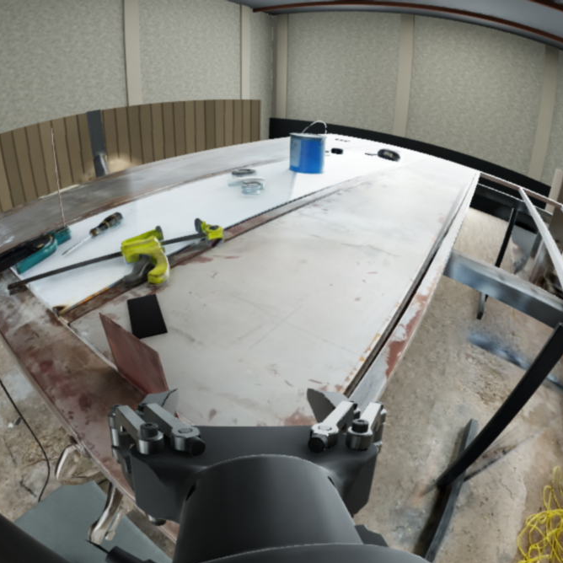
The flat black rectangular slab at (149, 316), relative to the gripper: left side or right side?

Left, no doubt.

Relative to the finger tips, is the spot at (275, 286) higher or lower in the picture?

In the picture, the spot at (275, 286) appears higher than the finger tips.

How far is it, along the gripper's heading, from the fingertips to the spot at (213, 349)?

I'd say 232 mm.

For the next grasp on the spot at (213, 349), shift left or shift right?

Left for the spot at (213, 349).

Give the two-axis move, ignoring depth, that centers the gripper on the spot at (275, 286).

Move 74 mm right and 79 mm up.

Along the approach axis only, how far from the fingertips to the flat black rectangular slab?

About 294 mm.

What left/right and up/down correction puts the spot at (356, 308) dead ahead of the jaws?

Translate 206 mm right and 42 mm up.

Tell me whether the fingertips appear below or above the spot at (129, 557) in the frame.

In the frame, the fingertips are above the spot at (129, 557).

